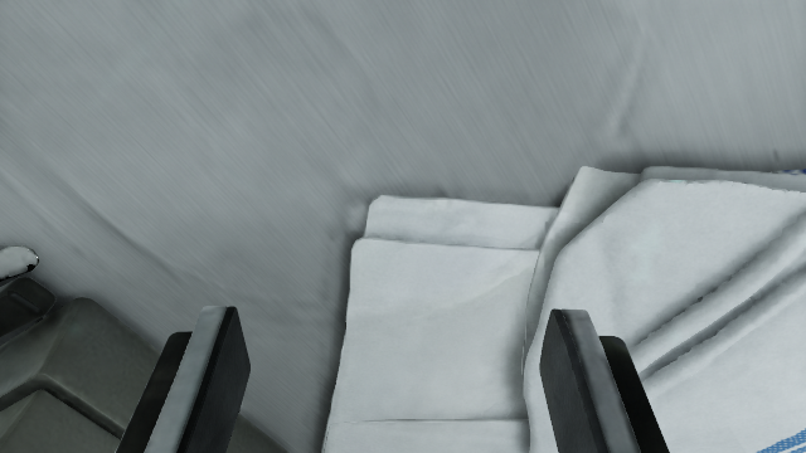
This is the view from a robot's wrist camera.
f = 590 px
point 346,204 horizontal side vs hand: left
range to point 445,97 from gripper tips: 10.5 centimetres
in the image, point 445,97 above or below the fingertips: above
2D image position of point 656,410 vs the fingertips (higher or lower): lower
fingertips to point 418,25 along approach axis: 10.5 centimetres
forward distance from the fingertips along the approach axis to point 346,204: 10.2 centimetres
